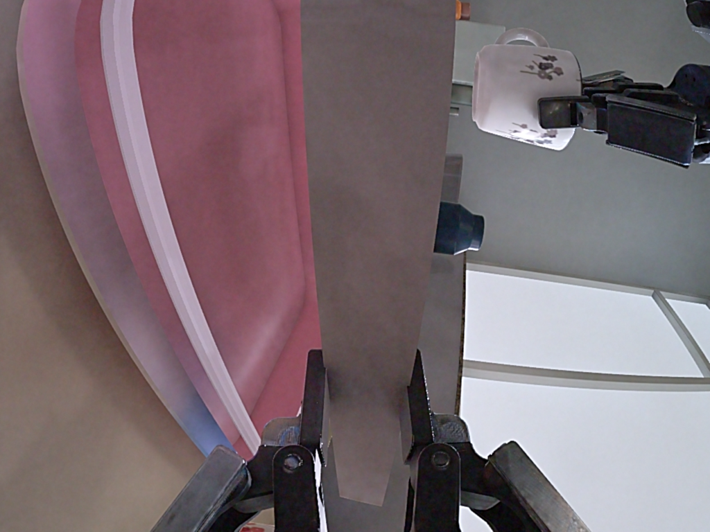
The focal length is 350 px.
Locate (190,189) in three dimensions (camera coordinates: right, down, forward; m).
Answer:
(-0.089, -0.041, 0.173)

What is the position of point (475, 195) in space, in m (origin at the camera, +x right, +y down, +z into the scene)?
(0.517, -0.303, 1.442)

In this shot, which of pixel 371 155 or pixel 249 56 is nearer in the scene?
pixel 371 155

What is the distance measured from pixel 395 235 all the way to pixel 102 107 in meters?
0.12

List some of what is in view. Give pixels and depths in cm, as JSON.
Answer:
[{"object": "long flat board", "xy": [362, 54], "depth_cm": 5.7}, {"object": "white mug", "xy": [516, 82], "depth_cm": 19.9}]

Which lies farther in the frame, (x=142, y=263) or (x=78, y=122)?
(x=142, y=263)

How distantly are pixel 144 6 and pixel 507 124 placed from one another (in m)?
0.23

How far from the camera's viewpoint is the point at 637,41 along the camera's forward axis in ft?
2.99

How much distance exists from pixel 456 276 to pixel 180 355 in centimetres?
88.8

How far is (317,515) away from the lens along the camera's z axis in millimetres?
73

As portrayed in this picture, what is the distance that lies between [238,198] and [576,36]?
150.7 cm

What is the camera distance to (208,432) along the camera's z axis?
5.93 inches

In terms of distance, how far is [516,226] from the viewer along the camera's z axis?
1.45 m

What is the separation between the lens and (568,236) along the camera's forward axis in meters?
1.41

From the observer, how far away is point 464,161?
138.3 cm

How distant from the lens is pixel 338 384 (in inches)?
4.61

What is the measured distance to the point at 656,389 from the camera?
84.9 centimetres
